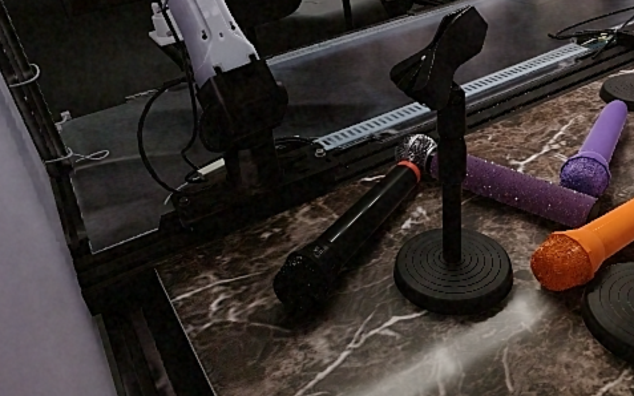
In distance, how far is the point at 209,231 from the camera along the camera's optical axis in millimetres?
631

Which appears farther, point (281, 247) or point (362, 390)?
point (281, 247)

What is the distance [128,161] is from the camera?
2.640 feet

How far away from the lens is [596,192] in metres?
0.557

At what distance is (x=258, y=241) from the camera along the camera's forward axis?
0.610 m

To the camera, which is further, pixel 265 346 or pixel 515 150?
pixel 515 150

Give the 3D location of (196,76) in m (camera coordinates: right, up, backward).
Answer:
(-0.130, 0.131, -0.583)

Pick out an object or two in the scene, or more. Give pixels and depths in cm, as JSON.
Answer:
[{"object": "purple glittery microphone", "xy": [497, 181], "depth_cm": 58.4}, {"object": "black microphone stand", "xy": [479, 269], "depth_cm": 49.9}, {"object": "orange microphone", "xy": [569, 250], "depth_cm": 46.3}]

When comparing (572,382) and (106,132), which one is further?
(106,132)

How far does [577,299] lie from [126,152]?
646 millimetres

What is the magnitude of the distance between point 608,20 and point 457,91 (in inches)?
32.32

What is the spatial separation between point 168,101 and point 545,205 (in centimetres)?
68.3

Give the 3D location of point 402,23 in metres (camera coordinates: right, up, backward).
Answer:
(0.188, 0.387, -1.185)

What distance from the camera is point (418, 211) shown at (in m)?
0.615

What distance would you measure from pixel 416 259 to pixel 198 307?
21.6 centimetres

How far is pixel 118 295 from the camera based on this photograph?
593 mm

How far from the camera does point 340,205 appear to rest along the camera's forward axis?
0.646 m

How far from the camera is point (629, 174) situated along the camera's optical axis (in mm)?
619
